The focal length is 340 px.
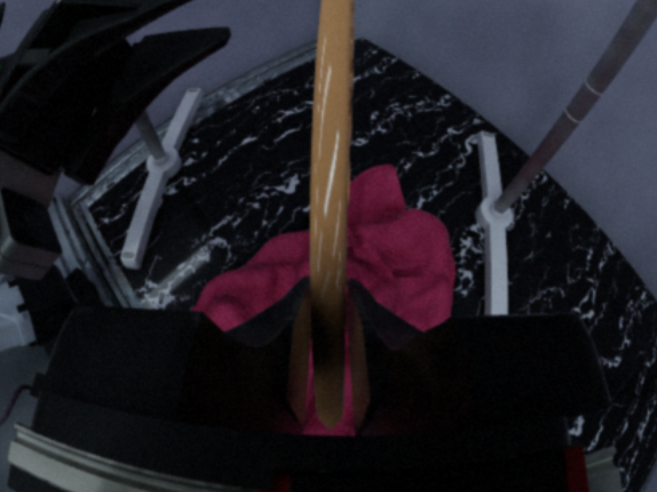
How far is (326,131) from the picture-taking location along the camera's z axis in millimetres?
115

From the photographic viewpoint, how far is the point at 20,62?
9.5 centimetres

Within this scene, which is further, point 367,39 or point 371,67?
point 367,39

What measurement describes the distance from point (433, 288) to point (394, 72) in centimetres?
48.6

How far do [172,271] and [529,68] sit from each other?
680 mm

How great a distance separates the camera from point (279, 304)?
0.102 meters

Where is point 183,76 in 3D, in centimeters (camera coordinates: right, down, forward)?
(-28.7, -34.1, 57.9)

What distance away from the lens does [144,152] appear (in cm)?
57.8

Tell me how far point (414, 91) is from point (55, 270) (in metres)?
0.689

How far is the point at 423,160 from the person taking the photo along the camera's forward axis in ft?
1.846

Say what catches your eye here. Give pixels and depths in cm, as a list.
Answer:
- orange hanger (337,178): 11.5 cm

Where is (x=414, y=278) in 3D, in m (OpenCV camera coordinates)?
(0.118, 0.043, 0.455)

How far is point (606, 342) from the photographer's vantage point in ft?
1.436

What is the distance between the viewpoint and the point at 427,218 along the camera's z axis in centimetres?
45.8

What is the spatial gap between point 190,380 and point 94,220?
2.017ft

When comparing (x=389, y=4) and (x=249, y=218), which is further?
(x=389, y=4)

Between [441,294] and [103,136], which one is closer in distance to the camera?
[103,136]

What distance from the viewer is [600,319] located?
1.491 feet
